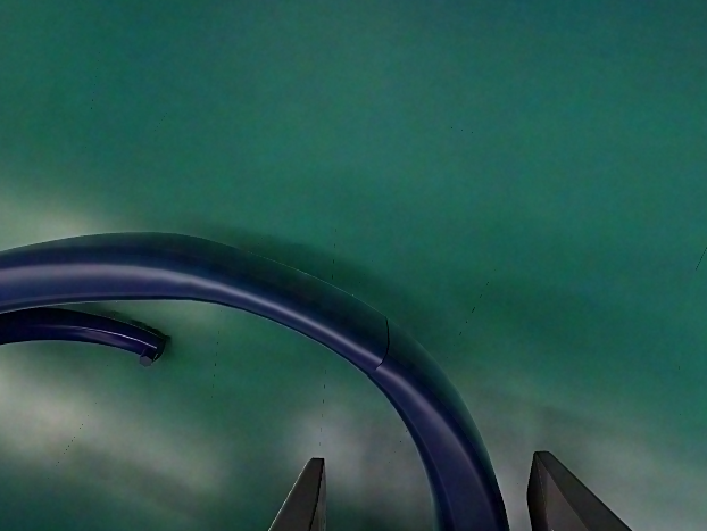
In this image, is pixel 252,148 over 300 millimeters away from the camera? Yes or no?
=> No.
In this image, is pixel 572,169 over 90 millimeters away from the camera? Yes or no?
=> Yes.
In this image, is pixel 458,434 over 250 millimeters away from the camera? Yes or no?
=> No.
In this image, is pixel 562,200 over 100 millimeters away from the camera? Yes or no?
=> Yes.
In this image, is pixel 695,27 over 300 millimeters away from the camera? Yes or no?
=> No.
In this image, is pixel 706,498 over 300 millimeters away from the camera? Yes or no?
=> No.
